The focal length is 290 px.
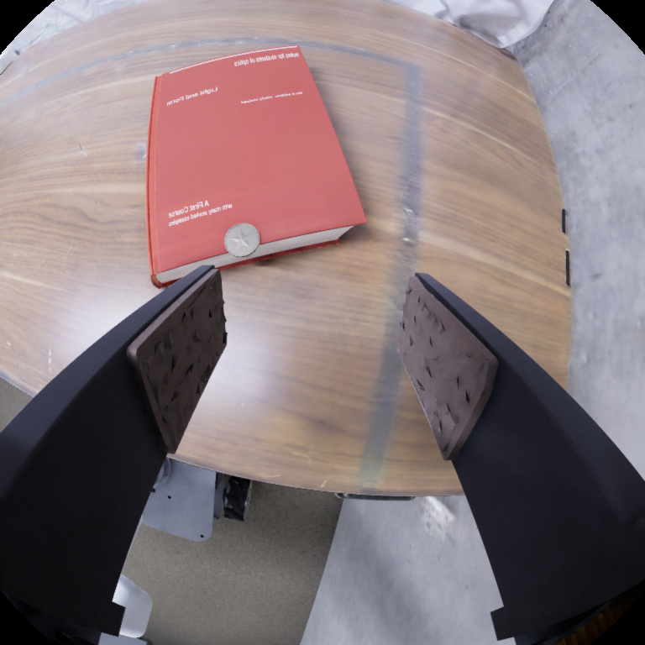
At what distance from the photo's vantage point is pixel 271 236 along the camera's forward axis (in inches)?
7.29

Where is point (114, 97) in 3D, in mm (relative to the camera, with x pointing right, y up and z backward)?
(-268, 291, -221)

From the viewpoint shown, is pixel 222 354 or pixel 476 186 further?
pixel 476 186

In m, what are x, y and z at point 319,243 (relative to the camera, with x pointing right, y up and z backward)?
(-0.002, 0.063, -0.223)

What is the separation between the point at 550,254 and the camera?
0.252 metres

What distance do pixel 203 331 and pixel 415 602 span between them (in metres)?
0.649

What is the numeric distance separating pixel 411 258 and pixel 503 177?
0.565 feet

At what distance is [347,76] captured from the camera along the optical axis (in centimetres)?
24.8

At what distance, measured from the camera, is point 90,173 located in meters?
0.211

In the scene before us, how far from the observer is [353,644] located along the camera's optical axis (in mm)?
459

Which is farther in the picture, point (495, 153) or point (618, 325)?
point (495, 153)

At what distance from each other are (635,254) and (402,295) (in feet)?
0.875

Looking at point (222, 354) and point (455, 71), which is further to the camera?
point (455, 71)

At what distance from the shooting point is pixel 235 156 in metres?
0.188

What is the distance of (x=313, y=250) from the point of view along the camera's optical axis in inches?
8.85

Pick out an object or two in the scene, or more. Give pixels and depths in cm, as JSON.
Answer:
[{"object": "red book", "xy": [285, 157], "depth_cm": 19.1}, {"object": "coin", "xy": [235, 244], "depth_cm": 18.1}]

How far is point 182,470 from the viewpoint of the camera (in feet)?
2.381

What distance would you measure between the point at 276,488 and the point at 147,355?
46.92 inches
